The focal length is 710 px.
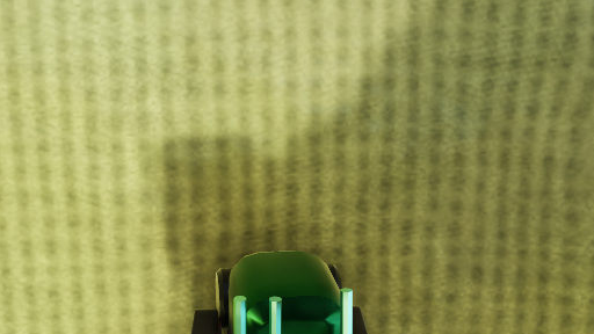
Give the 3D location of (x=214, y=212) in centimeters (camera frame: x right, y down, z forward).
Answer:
(-2.1, 1.2, 18.2)

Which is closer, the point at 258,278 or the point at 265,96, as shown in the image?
the point at 258,278

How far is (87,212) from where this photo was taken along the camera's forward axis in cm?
17.8

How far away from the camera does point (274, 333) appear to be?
0.469 feet

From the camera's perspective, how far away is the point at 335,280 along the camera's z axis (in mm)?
163

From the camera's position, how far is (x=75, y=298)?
18.4cm

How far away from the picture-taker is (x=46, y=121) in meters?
0.17

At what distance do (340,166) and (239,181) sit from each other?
1.03 inches

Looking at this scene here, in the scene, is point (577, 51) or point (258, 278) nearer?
point (258, 278)

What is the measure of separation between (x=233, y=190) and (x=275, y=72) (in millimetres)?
32

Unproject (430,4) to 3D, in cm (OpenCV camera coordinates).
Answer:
(3.2, -4.0, 17.5)

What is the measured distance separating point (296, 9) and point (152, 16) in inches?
1.37

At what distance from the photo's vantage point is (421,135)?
18.3 cm

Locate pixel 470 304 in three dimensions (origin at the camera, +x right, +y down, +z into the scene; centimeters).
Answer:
(4.6, 3.7, 19.6)

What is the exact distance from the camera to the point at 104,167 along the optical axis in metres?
0.18

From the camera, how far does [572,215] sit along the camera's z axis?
19.1cm

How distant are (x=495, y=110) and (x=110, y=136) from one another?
97 millimetres

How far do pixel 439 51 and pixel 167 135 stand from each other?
0.231 ft

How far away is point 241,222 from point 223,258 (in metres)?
0.01

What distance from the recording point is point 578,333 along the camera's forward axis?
0.655 ft

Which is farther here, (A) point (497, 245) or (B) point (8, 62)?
(A) point (497, 245)
